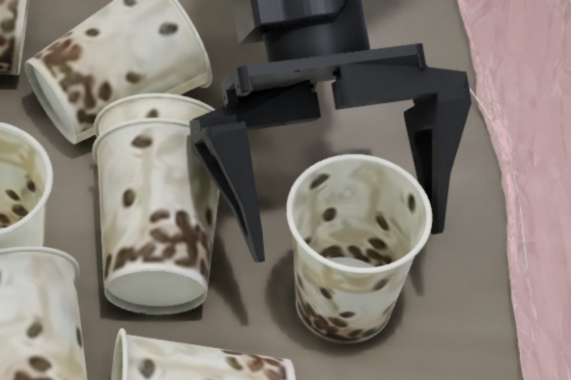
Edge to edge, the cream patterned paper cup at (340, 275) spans 7.4 centimetres.
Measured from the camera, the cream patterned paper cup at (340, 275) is 81.9 centimetres away.
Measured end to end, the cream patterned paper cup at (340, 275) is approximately 10.8 centimetres.
